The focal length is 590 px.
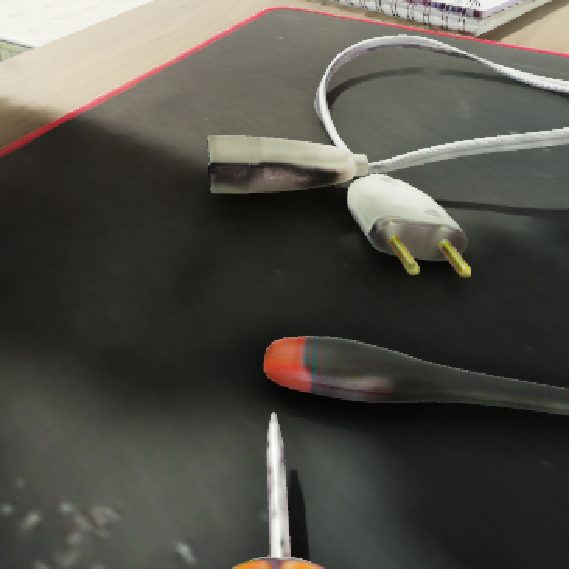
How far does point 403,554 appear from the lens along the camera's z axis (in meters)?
0.129

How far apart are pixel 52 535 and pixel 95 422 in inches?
1.26

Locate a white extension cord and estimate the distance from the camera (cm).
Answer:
(422, 219), 20.0 cm

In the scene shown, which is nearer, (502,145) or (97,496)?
(97,496)

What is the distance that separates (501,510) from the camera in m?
0.138

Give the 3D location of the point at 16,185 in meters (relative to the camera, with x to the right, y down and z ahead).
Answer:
(-0.113, -0.041, 0.242)

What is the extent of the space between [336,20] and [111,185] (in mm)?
250

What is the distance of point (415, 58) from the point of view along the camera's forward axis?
0.368 m

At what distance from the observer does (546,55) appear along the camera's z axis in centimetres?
37.7

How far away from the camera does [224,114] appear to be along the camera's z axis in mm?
301

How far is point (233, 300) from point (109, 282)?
4.3 cm

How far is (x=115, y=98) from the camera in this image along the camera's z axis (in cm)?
31.2

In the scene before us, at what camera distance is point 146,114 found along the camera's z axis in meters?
0.298

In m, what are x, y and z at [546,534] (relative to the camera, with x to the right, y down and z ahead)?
(0.059, 0.057, 0.135)

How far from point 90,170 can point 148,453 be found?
150 millimetres

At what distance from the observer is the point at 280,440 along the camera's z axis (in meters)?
0.134

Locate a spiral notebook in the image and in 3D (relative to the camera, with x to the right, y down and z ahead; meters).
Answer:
[476, 8], at (0.123, -0.178, 0.398)
